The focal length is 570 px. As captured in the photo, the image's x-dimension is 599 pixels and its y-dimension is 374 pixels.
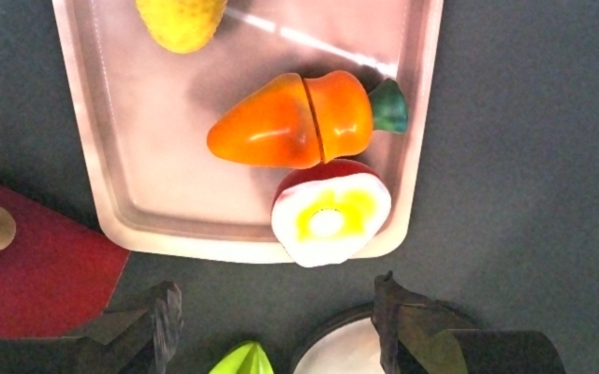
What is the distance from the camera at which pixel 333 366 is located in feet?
0.967

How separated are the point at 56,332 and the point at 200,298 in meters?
0.099

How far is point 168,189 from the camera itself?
0.275m

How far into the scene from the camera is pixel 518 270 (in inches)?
11.79

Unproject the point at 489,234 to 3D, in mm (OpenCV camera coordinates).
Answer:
(96, 24, 288)

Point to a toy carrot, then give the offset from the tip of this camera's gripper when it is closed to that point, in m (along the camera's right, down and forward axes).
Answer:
(345, 130), offset (0.024, -0.056, 0.031)

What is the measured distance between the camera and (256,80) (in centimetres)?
24.5

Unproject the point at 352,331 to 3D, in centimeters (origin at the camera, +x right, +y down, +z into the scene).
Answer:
(2.8, 7.6, 30.1)

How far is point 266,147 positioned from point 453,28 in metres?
0.092

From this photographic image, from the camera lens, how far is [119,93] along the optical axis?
0.249 metres

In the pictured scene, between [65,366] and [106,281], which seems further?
[106,281]

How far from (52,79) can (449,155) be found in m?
0.181

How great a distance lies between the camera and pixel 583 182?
271 mm

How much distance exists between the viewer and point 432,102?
9.89 inches

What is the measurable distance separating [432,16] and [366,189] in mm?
75

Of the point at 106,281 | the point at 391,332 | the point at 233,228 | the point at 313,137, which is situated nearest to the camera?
the point at 391,332

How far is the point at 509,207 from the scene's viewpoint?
27.9 centimetres

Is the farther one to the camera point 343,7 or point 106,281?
point 106,281
